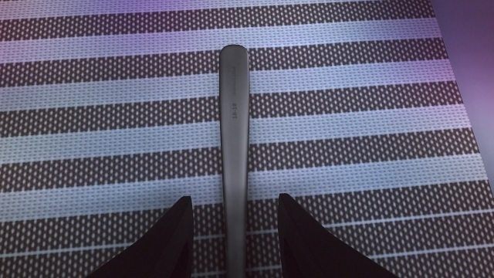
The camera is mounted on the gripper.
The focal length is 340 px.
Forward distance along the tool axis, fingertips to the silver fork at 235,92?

Approximately 4.5cm.

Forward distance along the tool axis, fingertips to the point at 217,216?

Approximately 0.9cm.

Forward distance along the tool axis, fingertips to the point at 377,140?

Approximately 3.2cm.

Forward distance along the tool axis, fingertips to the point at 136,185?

Approximately 1.9cm.

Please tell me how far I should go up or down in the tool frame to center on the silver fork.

2.4cm up.

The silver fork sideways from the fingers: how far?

I'd say 0.1cm right.

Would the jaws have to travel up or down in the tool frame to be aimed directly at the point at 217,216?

The gripper should go down.

